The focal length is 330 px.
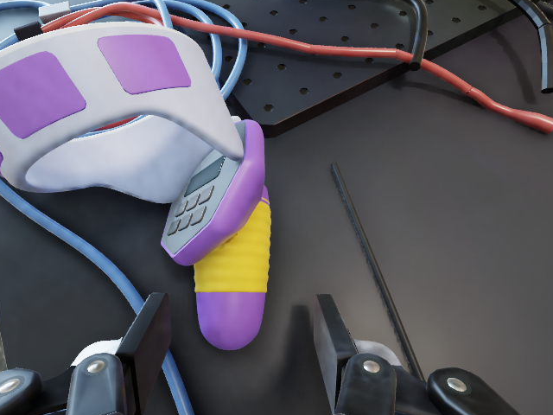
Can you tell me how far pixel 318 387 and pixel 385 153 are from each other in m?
0.129

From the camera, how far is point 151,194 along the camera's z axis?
0.539 ft

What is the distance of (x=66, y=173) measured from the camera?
14.1 centimetres

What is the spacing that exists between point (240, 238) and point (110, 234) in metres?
0.082

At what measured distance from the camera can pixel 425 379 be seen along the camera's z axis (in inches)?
5.68

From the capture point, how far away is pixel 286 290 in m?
0.159

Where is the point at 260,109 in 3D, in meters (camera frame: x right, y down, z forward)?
(-0.010, -0.058, 0.193)

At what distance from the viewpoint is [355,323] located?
0.153 metres

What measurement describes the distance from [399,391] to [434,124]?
16.7cm

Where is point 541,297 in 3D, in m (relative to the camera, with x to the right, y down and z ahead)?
(0.122, 0.041, 0.161)

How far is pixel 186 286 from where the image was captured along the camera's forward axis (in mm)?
158

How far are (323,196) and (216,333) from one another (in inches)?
3.60

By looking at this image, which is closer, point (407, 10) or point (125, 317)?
point (125, 317)

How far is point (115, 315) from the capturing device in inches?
5.96

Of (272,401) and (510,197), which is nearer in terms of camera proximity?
(272,401)

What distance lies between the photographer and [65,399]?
0.264 feet

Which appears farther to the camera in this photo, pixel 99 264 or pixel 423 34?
pixel 423 34
